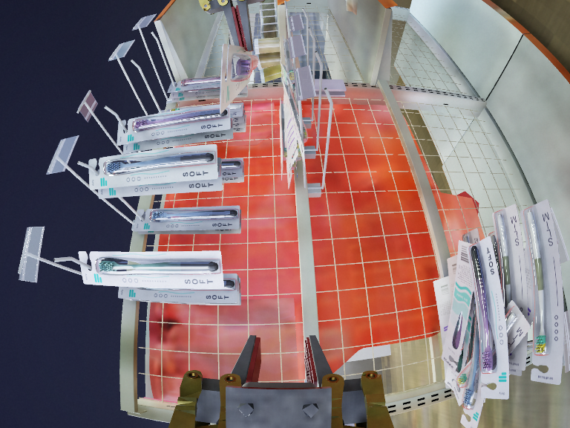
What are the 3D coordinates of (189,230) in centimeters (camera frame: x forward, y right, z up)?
(54.7, -19.8, -3.5)

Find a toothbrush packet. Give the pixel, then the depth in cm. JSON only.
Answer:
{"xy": [185, 120], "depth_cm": 45.5}

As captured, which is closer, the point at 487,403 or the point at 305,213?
the point at 305,213

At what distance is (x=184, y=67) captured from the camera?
782 mm

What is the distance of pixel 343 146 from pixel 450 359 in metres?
0.626

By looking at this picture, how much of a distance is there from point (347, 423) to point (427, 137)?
1.803m

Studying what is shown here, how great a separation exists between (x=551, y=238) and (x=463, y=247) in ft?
0.521

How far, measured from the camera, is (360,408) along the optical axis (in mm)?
112

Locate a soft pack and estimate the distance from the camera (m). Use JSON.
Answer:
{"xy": [123, 172], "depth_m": 0.373}

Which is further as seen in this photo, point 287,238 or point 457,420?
point 457,420

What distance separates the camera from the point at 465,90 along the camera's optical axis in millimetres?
939

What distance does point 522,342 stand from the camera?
24.2 centimetres

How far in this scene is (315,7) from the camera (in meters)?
1.259

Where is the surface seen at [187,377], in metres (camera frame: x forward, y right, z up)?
(0.114, -0.049, -0.081)

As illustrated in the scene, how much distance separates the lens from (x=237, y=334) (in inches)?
21.52

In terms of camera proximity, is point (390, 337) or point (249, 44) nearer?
point (249, 44)

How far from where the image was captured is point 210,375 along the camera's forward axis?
1.649 feet

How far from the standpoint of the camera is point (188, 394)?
103 millimetres

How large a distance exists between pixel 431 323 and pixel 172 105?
922 millimetres

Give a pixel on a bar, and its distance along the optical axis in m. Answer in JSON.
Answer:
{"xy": [126, 346], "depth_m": 0.438}
